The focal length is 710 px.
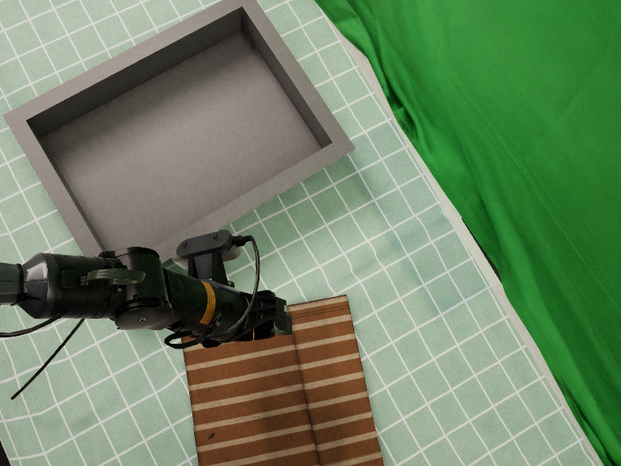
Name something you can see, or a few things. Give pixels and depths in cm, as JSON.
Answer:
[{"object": "tub", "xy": [169, 176], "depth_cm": 99.2}]

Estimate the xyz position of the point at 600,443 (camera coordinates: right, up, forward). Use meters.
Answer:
(0.387, -0.281, 0.946)

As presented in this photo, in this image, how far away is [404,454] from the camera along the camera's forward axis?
0.932m

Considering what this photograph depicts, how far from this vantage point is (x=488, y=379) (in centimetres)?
96.2

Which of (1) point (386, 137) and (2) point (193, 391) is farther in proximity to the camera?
(1) point (386, 137)

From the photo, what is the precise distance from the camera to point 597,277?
0.832 m

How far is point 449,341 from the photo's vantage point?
0.970 meters

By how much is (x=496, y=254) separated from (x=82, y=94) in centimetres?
61.0

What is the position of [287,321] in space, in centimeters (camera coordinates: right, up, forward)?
(-2.7, -10.6, 84.5)

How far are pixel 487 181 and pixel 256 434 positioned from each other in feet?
1.516

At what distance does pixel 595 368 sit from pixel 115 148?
28.44 inches

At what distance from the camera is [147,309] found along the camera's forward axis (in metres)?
0.650

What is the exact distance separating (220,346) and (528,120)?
0.482m

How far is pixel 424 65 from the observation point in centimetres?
96.6

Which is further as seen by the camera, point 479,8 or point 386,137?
point 386,137

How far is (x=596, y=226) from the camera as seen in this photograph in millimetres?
779

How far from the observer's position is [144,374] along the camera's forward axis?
933mm

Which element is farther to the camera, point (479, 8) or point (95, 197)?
point (95, 197)
